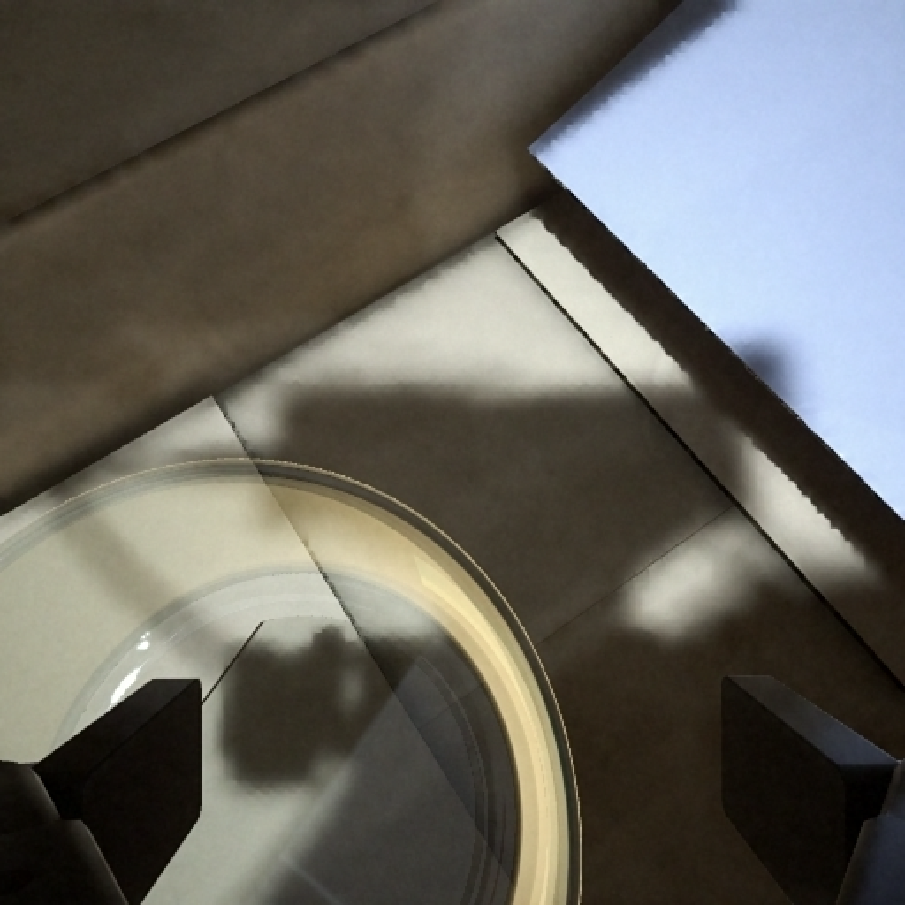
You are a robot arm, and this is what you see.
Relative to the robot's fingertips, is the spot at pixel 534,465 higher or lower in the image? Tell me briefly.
In the image, the spot at pixel 534,465 appears higher than the robot's fingertips.
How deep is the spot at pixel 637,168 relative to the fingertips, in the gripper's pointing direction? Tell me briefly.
0.096 m.
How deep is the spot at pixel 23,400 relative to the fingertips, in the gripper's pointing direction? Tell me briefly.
0.091 m.
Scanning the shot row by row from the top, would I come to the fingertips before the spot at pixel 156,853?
Yes.
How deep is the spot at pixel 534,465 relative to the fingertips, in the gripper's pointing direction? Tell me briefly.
0.117 m.
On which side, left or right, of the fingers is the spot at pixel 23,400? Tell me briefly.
Easy: left.
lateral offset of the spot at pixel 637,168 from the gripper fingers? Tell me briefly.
Looks like 0.054 m right.
